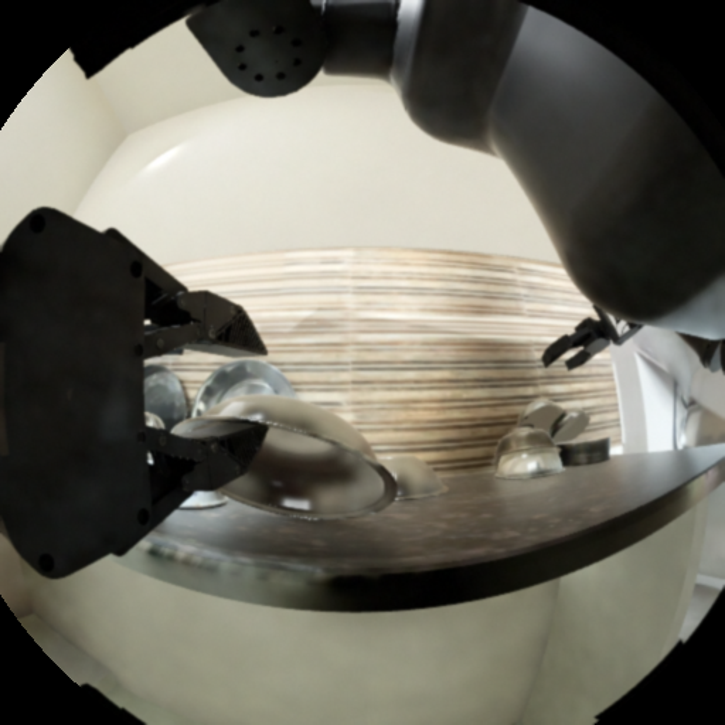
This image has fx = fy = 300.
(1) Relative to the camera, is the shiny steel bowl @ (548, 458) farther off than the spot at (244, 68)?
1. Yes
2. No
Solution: 1. Yes
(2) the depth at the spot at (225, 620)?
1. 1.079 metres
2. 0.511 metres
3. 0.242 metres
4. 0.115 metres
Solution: 2. 0.511 metres
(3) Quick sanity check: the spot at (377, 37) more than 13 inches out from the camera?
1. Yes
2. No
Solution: 2. No
